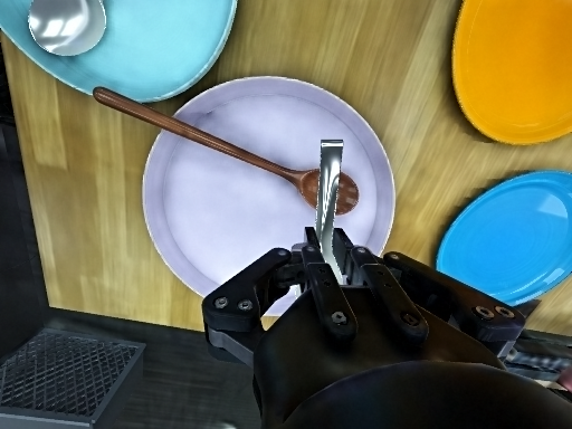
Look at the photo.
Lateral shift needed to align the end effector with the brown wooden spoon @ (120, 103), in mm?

About 155mm to the left.

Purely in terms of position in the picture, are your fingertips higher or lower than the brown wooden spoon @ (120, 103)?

In the picture, the fingertips appear lower than the brown wooden spoon @ (120, 103).

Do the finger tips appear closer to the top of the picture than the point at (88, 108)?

No.

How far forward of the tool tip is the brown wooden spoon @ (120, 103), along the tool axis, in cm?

1.1cm forward.

